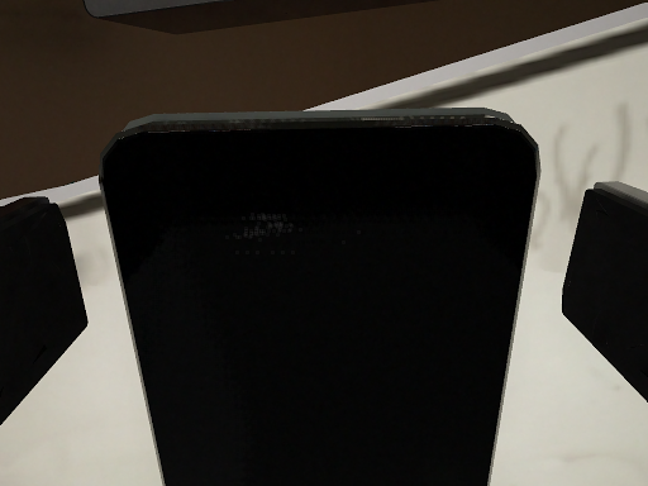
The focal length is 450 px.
- Estimate the distance between the camera and pixel 217,117.
A: 6.8 inches
B: 1.4 inches
C: 3.1 inches
D: 0.6 inches
- C: 3.1 inches
- Is pixel 217,117 left or right of the robot hand?
A: left
B: right
- A: left
- What is the up/down distance the TCP must travel in the tool frame to align with pixel 217,117?
A: 0.9 inches down
B: 0.9 inches up
- B: 0.9 inches up
